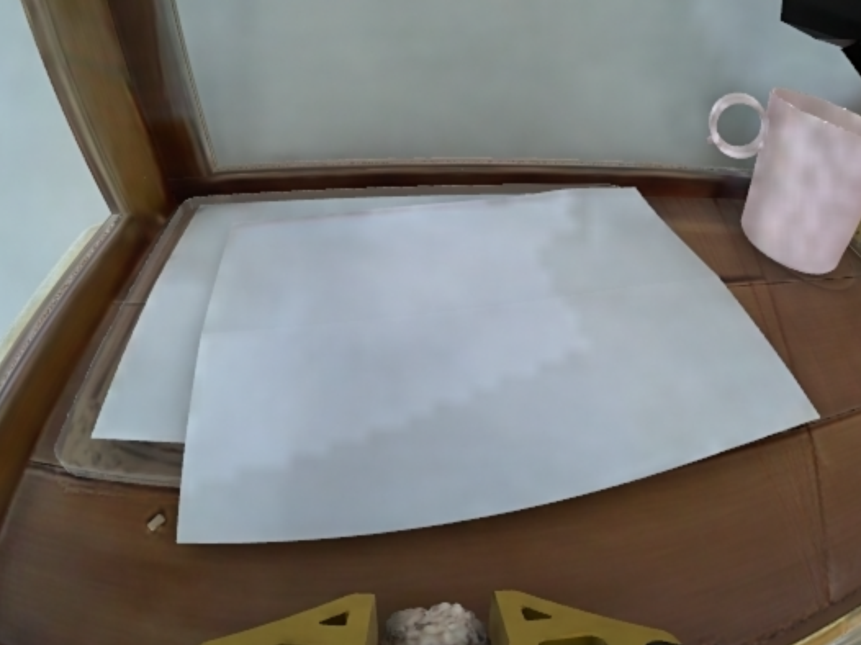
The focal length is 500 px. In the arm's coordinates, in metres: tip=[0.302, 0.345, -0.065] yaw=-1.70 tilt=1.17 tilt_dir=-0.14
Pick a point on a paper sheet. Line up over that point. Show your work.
Paper sheet: at (581, 318)
Going straight down, the gripper lands at: (428, 638)
Offset right in the picture ~ 0.060 m
Offset up in the picture ~ 0.109 m
Picture right, in the arm's axes = (cos(yaw), sin(yaw)) = (cos(-1.70), sin(-1.70)) = (-0.129, -0.992)
Picture up, in the arm's axes = (-sin(yaw), cos(yaw)) = (0.992, -0.129)
Move = offset right * picture right + offset up * picture up = 0.060 * (-0.129, -0.992) + 0.109 * (0.992, -0.129) = (0.100, -0.074) m
New position = tip + move = (0.302, 0.345) + (0.100, -0.074) = (0.402, 0.271) m
Distance to move = sqrt(0.100**2 + (-0.074)**2) = 0.124 m
Lined up already (within 0.02 m)? 0.124 >= 0.02, so no
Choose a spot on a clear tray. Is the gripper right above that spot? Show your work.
Clear tray: at (125, 454)
Going straight down, the gripper lands at: (428, 638)
Offset right in the picture ~ -0.096 m
Offset up in the picture ~ 0.045 m
Picture right, in the arm's axes = (cos(yaw), sin(yaw)) = (cos(-1.70), sin(-1.70)) = (-0.129, -0.992)
Picture up, in the arm's axes = (-sin(yaw), cos(yaw)) = (0.992, -0.129)
Move = offset right * picture right + offset up * picture up = -0.096 * (-0.129, -0.992) + 0.045 * (0.992, -0.129) = (0.057, 0.089) m
New position = tip + move = (0.302, 0.345) + (0.057, 0.089) = (0.359, 0.434) m
Distance to move = sqrt(0.057**2 + 0.089**2) = 0.106 m
Lined up (within 0.02 m)? 0.106 >= 0.02, so no
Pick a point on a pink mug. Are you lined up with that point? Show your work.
Pink mug: at (829, 185)
Going straight down, the gripper lands at: (428, 638)
Offset right in the picture ~ 0.212 m
Offset up in the picture ~ 0.155 m
Picture right, in the arm's axes = (cos(yaw), sin(yaw)) = (cos(-1.70), sin(-1.70)) = (-0.129, -0.992)
Picture up, in the arm's axes = (-sin(yaw), cos(yaw)) = (0.992, -0.129)
Move = offset right * picture right + offset up * picture up = 0.212 * (-0.129, -0.992) + 0.155 * (0.992, -0.129) = (0.126, -0.230) m
New position = tip + move = (0.302, 0.345) + (0.126, -0.230) = (0.428, 0.115) m
Distance to move = sqrt(0.126**2 + (-0.230)**2) = 0.262 m
Lined up (within 0.02 m)? 0.262 >= 0.02, so no
